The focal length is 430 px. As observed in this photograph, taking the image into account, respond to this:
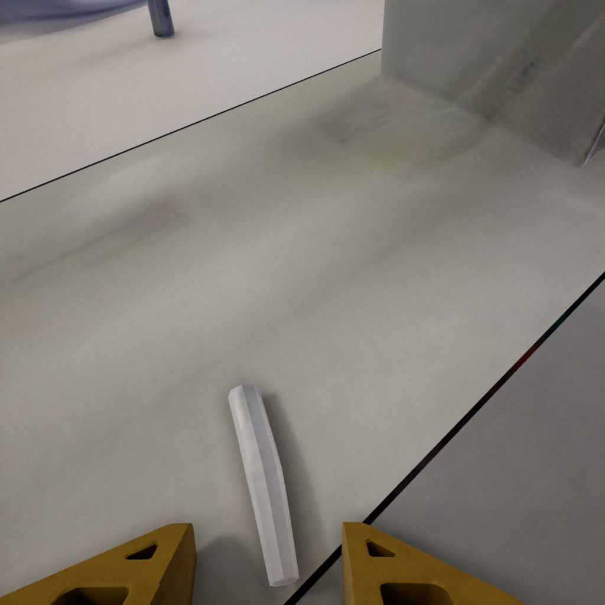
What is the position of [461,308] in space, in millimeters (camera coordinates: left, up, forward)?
(-51, -2, 138)

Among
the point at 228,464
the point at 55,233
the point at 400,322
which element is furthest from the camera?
the point at 55,233

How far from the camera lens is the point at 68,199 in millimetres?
170

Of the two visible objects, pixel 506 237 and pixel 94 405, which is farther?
pixel 506 237

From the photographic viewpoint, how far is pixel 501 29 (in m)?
0.174

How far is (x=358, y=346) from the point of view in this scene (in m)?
0.128

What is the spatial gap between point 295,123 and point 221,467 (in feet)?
0.533

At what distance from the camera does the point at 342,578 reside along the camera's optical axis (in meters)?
0.091

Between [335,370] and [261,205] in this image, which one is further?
[261,205]

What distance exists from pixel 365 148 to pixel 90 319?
0.135 m

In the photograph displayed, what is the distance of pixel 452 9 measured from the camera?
185mm

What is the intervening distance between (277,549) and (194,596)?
0.85 inches

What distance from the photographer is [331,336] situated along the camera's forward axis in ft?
0.429

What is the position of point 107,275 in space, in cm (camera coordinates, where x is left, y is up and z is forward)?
(6.6, 0.9, 14.5)

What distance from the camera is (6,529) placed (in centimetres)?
9.8

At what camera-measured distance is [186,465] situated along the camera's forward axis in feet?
0.350

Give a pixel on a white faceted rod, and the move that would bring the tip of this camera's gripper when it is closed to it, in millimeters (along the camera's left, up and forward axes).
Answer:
[265,497], offset (1, 8, 1)

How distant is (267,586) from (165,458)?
38 mm
